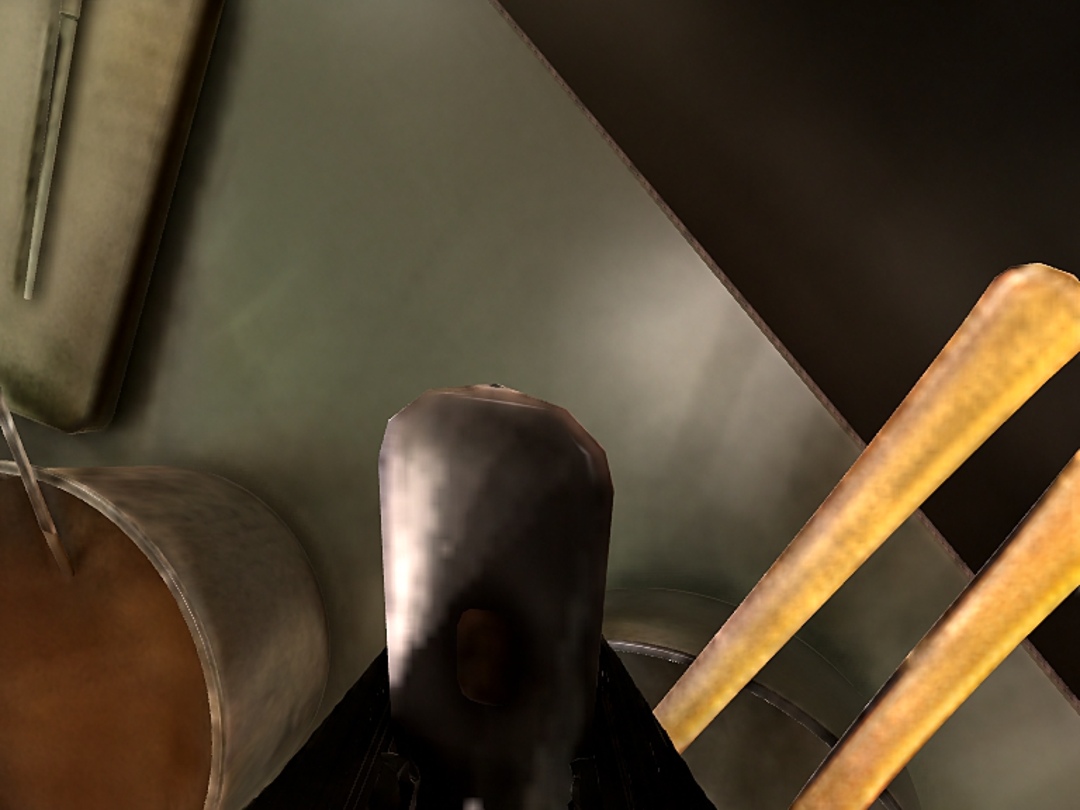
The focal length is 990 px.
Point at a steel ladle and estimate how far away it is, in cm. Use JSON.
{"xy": [487, 584], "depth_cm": 6.4}
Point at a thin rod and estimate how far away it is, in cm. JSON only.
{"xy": [72, 10], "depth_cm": 37.6}
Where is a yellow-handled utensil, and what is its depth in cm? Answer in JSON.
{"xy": [1006, 346], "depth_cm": 17.8}
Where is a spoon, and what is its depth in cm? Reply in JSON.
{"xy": [66, 567], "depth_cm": 32.9}
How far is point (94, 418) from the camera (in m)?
0.397
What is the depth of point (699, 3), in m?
1.113
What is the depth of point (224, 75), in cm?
38.5
